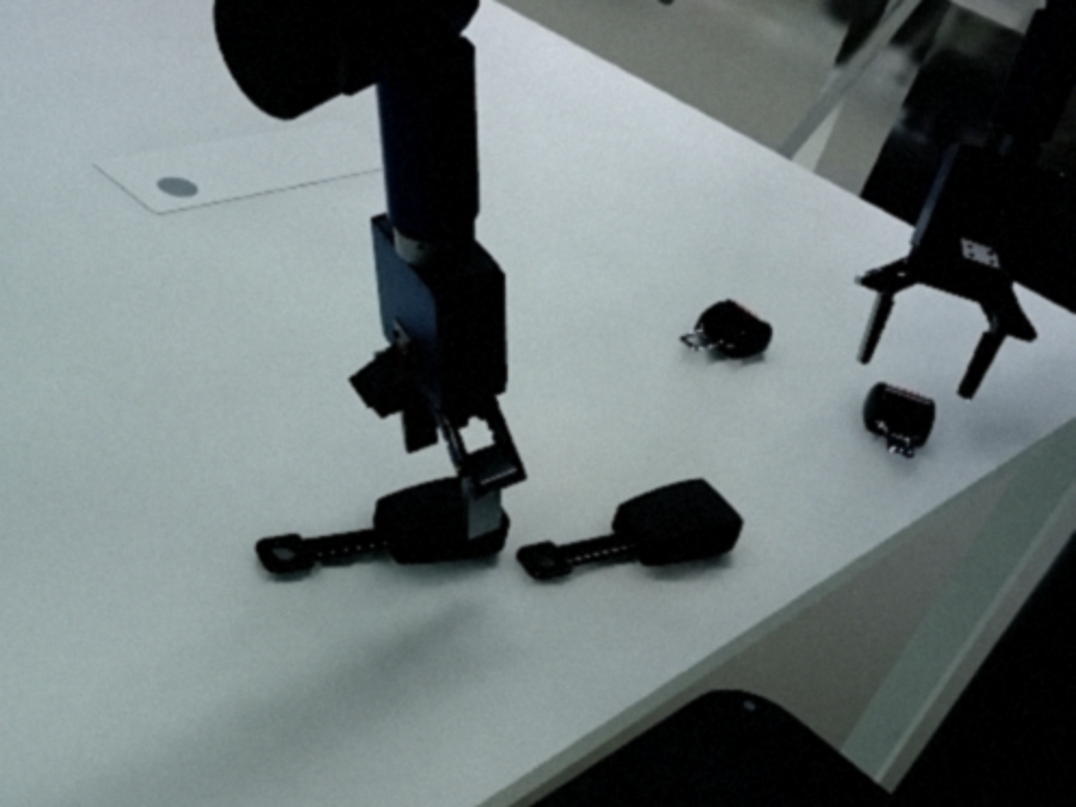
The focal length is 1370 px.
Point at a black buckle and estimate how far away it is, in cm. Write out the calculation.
Pixel: (907, 419)
Edges: (861, 409), (930, 432)
Span in pixels = sqrt((930 - 861)^2 + (432 - 409)^2) = 73 px
True span: about 5.5 cm
Depth = focal length * true span / span in pixels = 1370 * 5.5 / 73 = 103.2 cm
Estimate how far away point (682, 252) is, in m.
1.287
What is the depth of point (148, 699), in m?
0.716
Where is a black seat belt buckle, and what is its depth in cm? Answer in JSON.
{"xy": [413, 539], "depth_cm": 82.9}
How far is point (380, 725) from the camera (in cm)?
73.7
